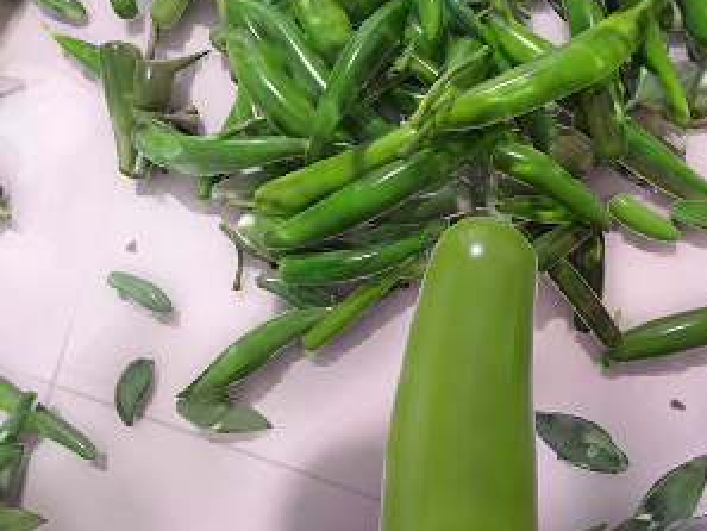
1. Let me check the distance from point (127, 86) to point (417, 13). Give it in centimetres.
20.2 centimetres
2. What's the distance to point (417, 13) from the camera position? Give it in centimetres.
31.7 centimetres
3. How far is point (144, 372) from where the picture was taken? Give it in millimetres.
393 millimetres
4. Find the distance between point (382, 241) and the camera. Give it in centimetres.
33.1 centimetres
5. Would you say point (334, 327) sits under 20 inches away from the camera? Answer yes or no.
Yes
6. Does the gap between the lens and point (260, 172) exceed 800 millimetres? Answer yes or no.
No
